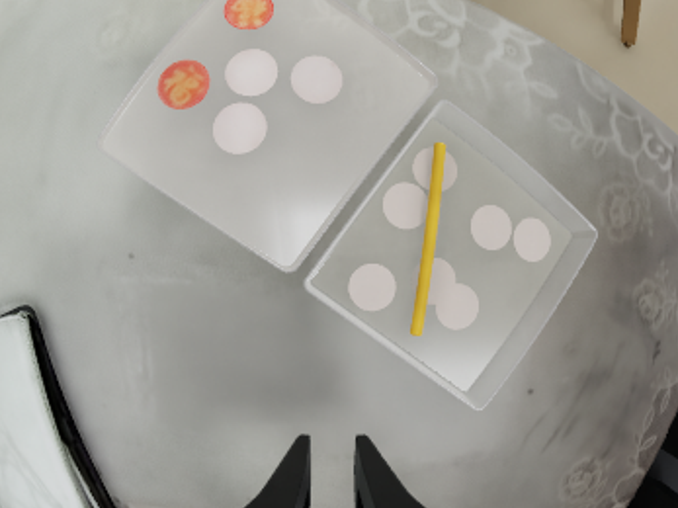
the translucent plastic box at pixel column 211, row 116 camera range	0.131 m.
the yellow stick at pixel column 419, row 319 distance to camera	0.145 m.
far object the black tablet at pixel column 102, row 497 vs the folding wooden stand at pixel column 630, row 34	The folding wooden stand.
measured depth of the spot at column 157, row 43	0.153 m.
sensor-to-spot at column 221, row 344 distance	0.151 m.
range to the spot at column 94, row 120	0.152 m.
